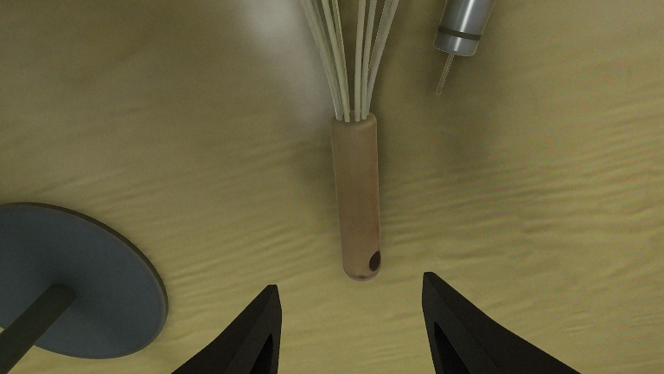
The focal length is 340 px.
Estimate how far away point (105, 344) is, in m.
0.262
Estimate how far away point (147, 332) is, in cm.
25.5
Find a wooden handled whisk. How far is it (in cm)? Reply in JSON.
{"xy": [349, 177], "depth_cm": 16.5}
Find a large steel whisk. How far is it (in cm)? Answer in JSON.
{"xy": [467, 22], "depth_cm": 14.0}
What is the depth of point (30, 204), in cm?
20.6
